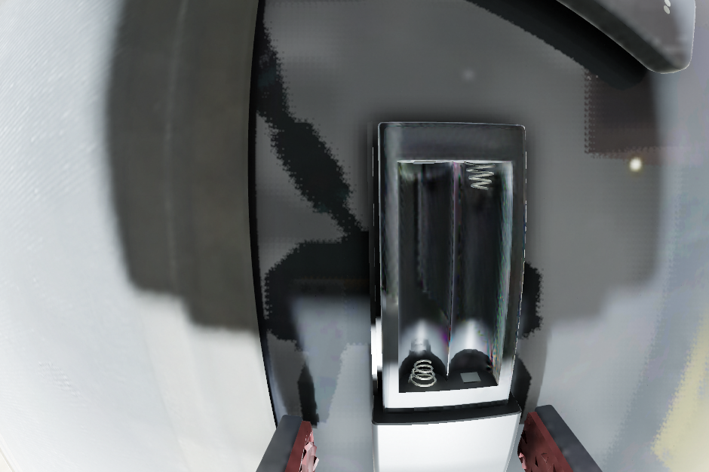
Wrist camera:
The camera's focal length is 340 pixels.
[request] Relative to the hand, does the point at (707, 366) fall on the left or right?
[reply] right
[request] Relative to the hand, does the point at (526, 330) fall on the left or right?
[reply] right
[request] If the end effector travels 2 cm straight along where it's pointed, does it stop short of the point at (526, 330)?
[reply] No.
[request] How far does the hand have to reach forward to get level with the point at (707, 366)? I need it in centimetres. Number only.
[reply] 0.8
